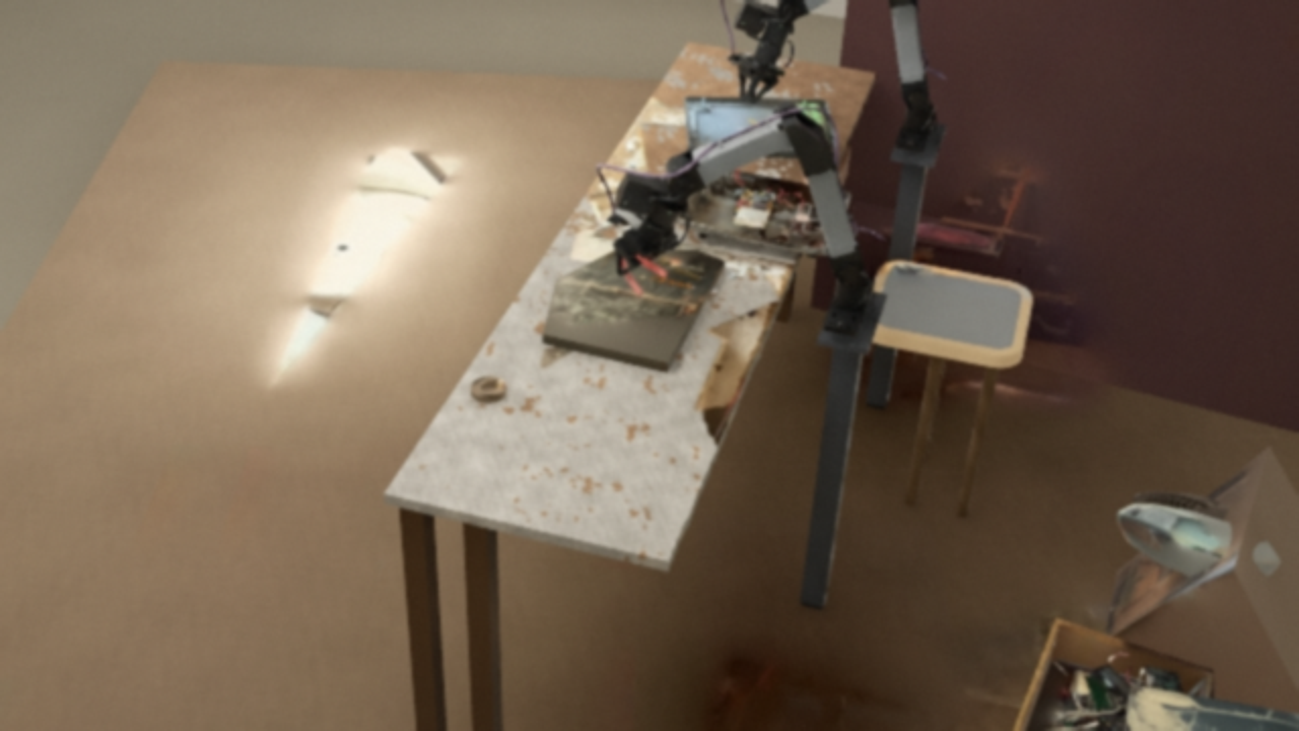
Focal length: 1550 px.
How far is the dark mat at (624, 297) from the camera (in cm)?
325.9
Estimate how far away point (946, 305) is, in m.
3.72
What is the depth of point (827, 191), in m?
2.95
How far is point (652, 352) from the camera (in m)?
3.01
